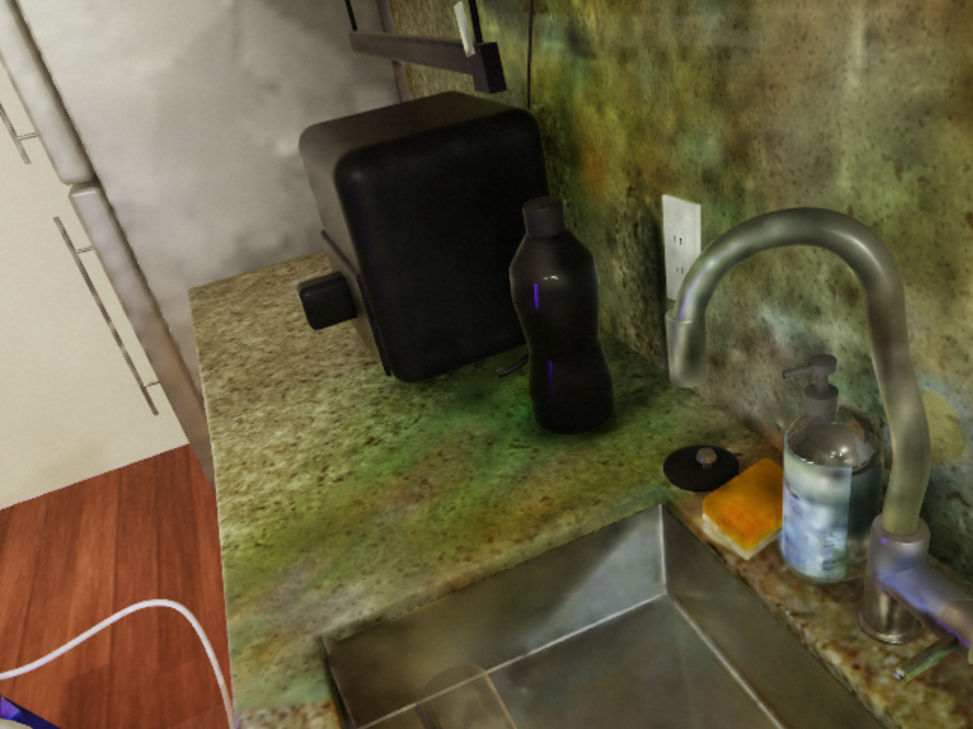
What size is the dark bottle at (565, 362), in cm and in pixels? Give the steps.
Physical size: about 24.5 cm
Edge pixels: (548, 237), (576, 434)
Size in the image = sqrt((576 - 548)^2 + (434 - 237)^2) = 199 px
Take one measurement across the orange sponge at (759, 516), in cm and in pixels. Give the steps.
Physical size: about 7.7 cm
Edge pixels: (732, 478), (775, 538)
Size in the image = sqrt((775 - 732)^2 + (538 - 478)^2) = 74 px
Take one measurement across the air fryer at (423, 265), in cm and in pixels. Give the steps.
Physical size: about 43.7 cm
Edge pixels: (422, 383), (425, 96)
Size in the image = sqrt((425 - 422)^2 + (383 - 96)^2) = 287 px
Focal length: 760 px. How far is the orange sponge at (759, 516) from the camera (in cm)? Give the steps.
Distance from the camera = focal length * physical size / size in the image = 760 * 7.7 / 74 = 79.1 cm
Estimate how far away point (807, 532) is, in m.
0.663
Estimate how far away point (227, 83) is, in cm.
156.7
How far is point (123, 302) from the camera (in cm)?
166.4
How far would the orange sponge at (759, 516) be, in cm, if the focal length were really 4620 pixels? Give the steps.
Distance from the camera = focal length * physical size / size in the image = 4620 * 7.7 / 74 = 480.7 cm
